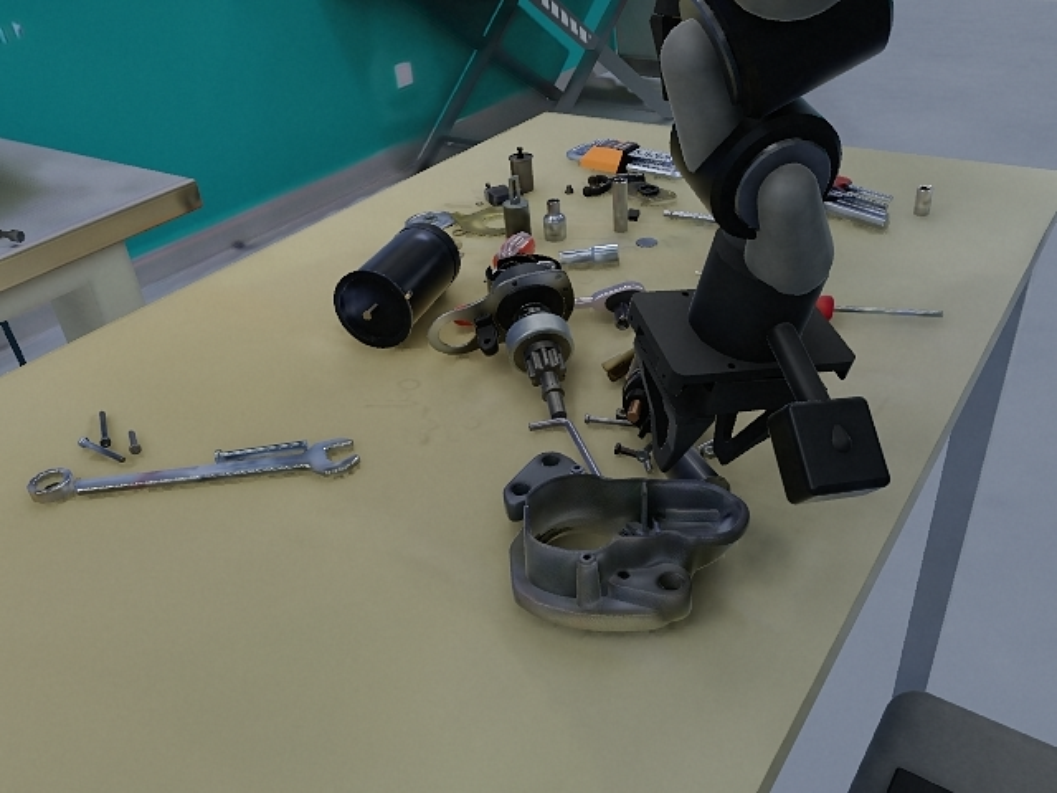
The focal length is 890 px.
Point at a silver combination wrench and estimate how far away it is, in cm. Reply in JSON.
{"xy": [104, 484], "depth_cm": 57.2}
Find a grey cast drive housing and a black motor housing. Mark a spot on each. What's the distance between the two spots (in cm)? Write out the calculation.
Grey cast drive housing: at (701, 529), depth ≈ 47.6 cm
Black motor housing: at (400, 268), depth ≈ 68.8 cm
Gap in the image plane ≈ 25.6 cm
Depth gap = 68.8 − 47.6 = 21.2 cm
Straight-line distance = √(gap in the image plane² + depth gap²) = √(25.6² + 21.2²) = 33.2 cm
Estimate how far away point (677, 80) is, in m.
0.336
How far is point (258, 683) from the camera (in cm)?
43.4
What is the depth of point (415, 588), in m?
0.480
